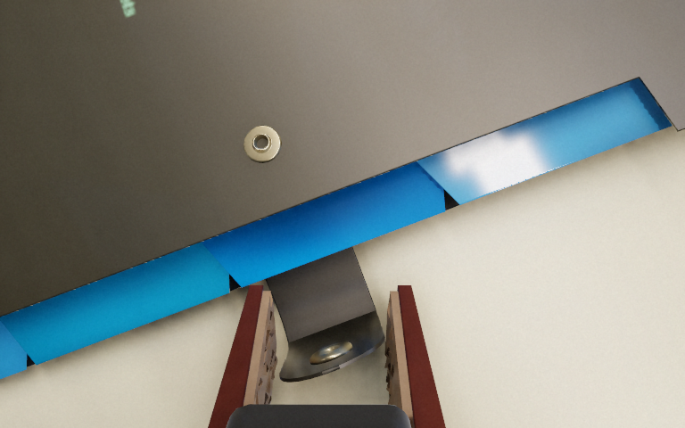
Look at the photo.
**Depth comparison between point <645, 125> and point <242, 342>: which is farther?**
Point <645, 125>.

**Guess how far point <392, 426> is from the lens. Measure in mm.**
Approx. 72mm.

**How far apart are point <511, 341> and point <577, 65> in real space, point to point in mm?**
Approx. 78mm.

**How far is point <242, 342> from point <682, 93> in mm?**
Approx. 131mm.

